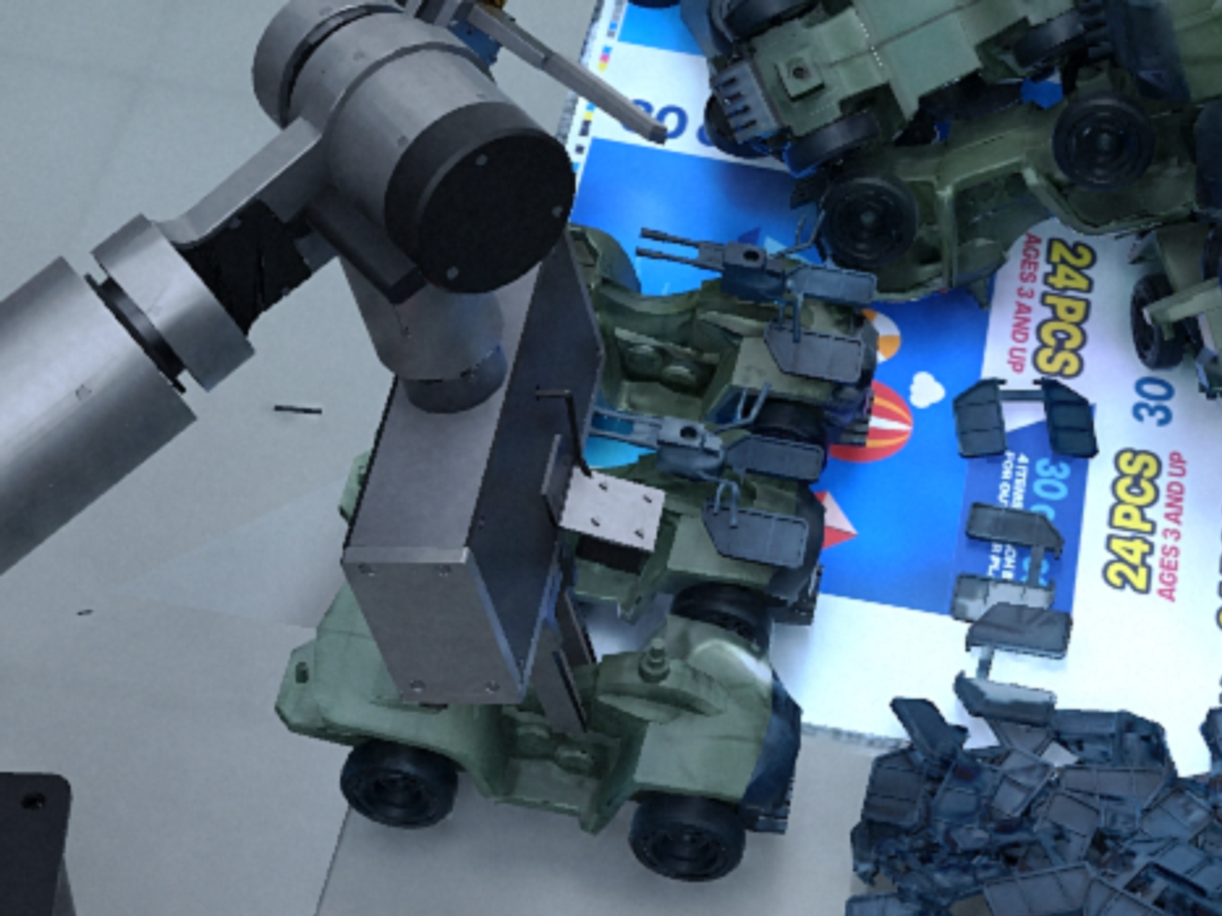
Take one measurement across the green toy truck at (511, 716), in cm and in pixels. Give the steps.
Physical size ≈ 20.1 cm
Edge pixels: (285, 674), (795, 770)
Size in the image = √((795 - 285)² + (770 - 674)²) = 519 px
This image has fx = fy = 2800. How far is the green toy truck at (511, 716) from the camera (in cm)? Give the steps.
Depth = focal length · physical size / size in the image = 2800 · 20.1 / 519 = 108.4 cm
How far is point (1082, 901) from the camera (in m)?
1.06
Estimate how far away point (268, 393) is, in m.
2.16
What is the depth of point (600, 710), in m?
1.06
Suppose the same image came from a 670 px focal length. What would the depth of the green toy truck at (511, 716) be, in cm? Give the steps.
Depth = focal length · physical size / size in the image = 670 · 20.1 / 519 = 25.9 cm
